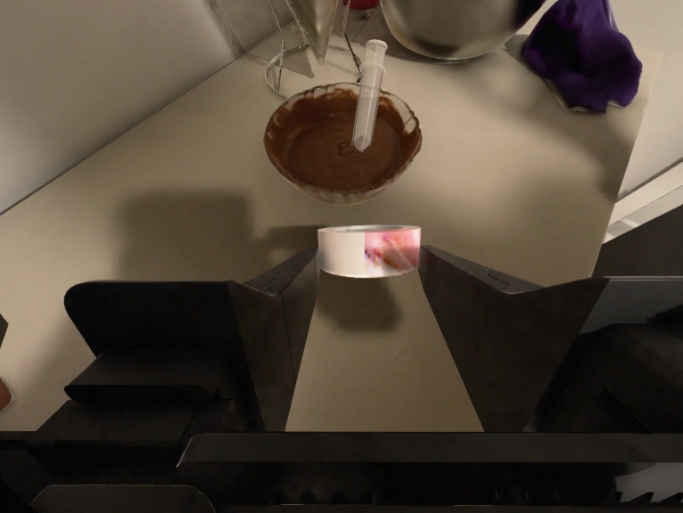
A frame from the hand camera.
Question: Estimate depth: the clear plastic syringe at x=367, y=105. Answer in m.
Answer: 0.195 m.

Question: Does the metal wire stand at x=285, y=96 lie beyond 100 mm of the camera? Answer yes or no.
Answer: Yes.

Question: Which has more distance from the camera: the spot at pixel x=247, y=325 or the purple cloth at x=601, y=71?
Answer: The purple cloth at x=601, y=71.

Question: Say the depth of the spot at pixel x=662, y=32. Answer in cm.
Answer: 61.8 cm.

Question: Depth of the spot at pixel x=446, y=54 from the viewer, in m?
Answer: 0.294 m.

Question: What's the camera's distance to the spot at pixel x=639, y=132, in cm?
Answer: 77.5 cm.

